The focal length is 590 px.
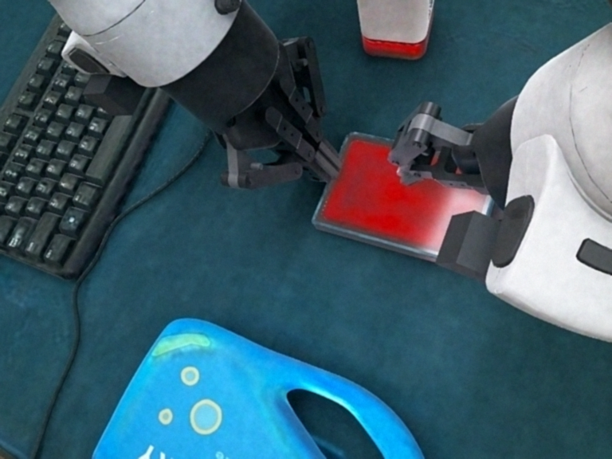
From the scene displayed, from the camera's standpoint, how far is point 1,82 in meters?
0.59

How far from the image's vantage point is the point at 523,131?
25.5cm

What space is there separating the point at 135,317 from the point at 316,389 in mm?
174

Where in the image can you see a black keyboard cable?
[76, 314]

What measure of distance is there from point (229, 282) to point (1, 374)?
203 millimetres

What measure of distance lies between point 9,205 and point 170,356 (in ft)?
0.75

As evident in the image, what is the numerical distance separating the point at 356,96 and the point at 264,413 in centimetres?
28.2

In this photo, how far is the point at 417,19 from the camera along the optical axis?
1.539 ft

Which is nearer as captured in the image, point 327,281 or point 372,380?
point 372,380

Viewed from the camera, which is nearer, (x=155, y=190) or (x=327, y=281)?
(x=327, y=281)

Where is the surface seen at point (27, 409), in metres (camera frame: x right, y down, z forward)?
(-0.223, 0.144, 0.474)

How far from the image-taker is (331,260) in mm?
473

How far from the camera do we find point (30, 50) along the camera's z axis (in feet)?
1.97

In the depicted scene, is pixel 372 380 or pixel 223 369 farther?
pixel 372 380

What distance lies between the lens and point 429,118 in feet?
1.08

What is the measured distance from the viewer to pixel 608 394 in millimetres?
408

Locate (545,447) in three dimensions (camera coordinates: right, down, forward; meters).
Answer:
(0.163, 0.148, 0.403)

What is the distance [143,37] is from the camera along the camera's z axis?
0.31m
